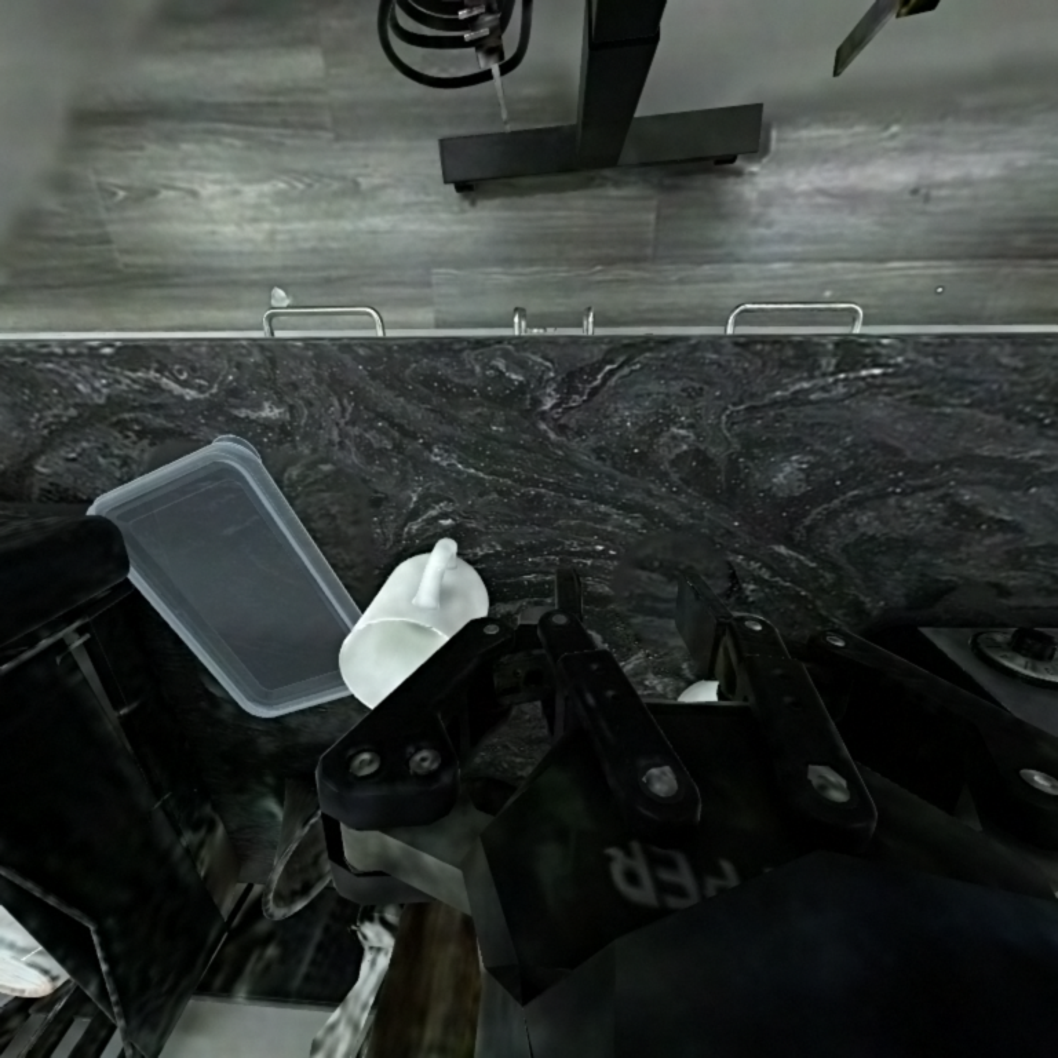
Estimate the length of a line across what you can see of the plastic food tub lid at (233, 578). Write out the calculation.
True size ≈ 22.2 cm
Edge pixels: (161, 467), (315, 705)
Apparent size = √((315 − 161)² + (705 − 467)²) = 283 px
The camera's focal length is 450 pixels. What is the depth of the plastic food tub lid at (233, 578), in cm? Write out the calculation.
Depth = focal length × true size / apparent size = 450 × 22.2 / 283 = 35.3 cm
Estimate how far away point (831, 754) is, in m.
0.07
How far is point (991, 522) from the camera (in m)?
0.30
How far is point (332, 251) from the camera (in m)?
1.02
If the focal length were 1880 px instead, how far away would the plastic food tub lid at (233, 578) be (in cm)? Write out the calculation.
Depth = focal length × true size / apparent size = 1880 × 22.2 / 283 = 147.5 cm
